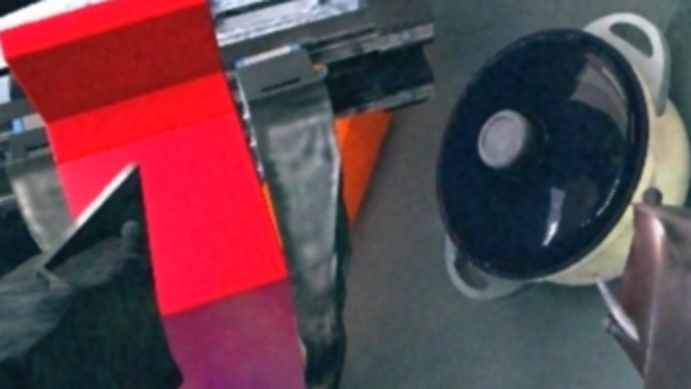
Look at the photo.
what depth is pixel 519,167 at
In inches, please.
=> 20.5
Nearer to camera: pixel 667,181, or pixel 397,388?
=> pixel 667,181
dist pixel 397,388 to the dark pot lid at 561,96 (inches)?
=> 8.1
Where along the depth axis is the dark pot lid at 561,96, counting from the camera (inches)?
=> 20.4
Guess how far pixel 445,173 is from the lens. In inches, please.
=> 22.2
